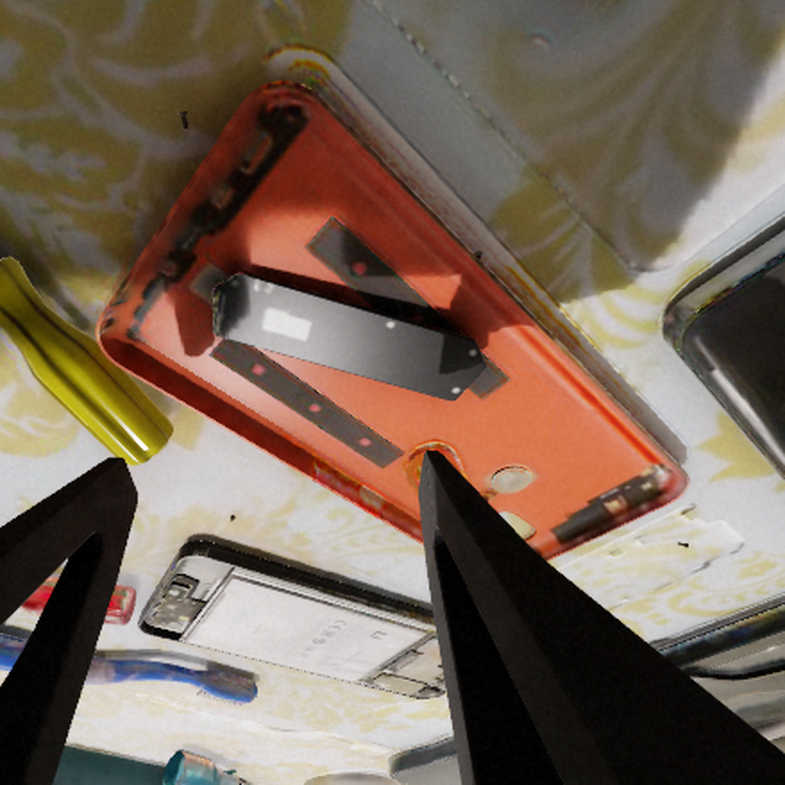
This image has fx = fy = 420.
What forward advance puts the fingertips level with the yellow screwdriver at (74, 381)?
1.8 centimetres.
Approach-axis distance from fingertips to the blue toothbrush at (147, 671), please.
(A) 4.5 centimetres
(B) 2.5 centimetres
B
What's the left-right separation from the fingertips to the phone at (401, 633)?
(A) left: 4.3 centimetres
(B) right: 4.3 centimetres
B
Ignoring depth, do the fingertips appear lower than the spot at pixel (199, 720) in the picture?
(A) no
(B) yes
A
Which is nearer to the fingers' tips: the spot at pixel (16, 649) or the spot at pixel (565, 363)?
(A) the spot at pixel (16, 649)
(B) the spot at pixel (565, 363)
B
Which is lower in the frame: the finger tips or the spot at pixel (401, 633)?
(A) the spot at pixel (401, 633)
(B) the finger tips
A
